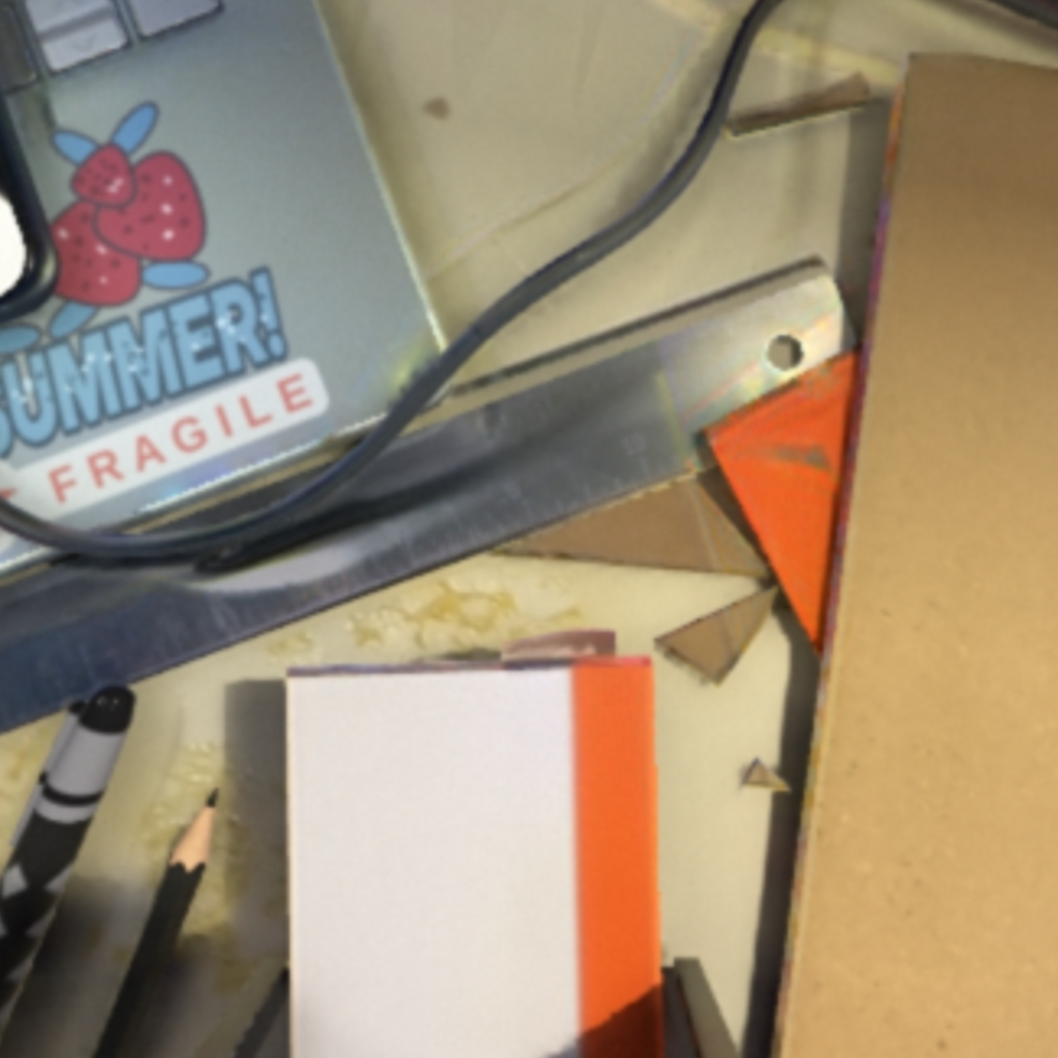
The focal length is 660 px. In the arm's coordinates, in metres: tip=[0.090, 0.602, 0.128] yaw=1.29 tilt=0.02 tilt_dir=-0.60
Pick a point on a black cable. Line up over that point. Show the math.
Black cable: at (333, 480)
Going straight down, the gripper lands at: (495, 920)
Gap right in the picture ≈ -0.028 m
Gap up in the picture ≈ 0.092 m
Picture right, in the arm's axes = (cos(yaw), sin(yaw)) = (cos(1.29), sin(1.29)) = (0.277, 0.961)
Picture up, in the arm's axes = (-sin(yaw), cos(yaw)) = (-0.961, 0.277)
Move = gap right × picture right + gap up × picture up = -0.028 × (0.277, 0.961) + 0.092 × (-0.961, 0.277) = (-0.096, -0.001) m
Goal = tip + move = (0.090, 0.602) + (-0.096, -0.001) = (-0.006, 0.601) m
Distance to move = √((-0.096)² + (-0.001)²) = 0.096 m
Already lined up (within 0.02 m)? 0.096 ≥ 0.02, so no
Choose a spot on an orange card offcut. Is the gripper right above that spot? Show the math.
Orange card offcut: at (789, 450)
Going straight down, the gripper lands at: (495, 920)
Gap right in the picture ≈ 0.060 m
Gap up in the picture ≈ 0.098 m
Picture right, in the arm's axes = (cos(yaw), sin(yaw)) = (cos(1.29), sin(1.29)) = (0.277, 0.961)
Picture up, in the arm's axes = (-sin(yaw), cos(yaw)) = (-0.961, 0.277)
Move = gap right × picture right + gap up × picture up = 0.060 × (0.277, 0.961) + 0.098 × (-0.961, 0.277) = (-0.078, 0.085) m
Goal = tip + move = (0.090, 0.602) + (-0.078, 0.085) = (0.012, 0.687) m
Distance to move = √((-0.078)² + 0.085²) = 0.115 m
Lined up (within 0.02 m)? 0.115 ≥ 0.02, so no
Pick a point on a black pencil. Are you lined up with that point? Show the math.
Black pencil: at (131, 1001)
Going straight down, the gripper lands at: (495, 920)
Gap right in the picture ≈ -0.072 m
Gap up in the picture ≈ -0.011 m
Picture right, in the arm's axes = (cos(yaw), sin(yaw)) = (cos(1.29), sin(1.29)) = (0.277, 0.961)
Picture up, in the arm's axes = (-sin(yaw), cos(yaw)) = (-0.961, 0.277)
Move = gap right × picture right + gap up × picture up = -0.072 × (0.277, 0.961) + (-0.011) × (-0.961, 0.277) = (-0.009, -0.072) m
Goal = tip + move = (0.090, 0.602) + (-0.009, -0.072) = (0.081, 0.530) m
Distance to move = √((-0.009)² + (-0.072)²) = 0.073 m
Lined up (within 0.02 m)? 0.073 ≥ 0.02, so no
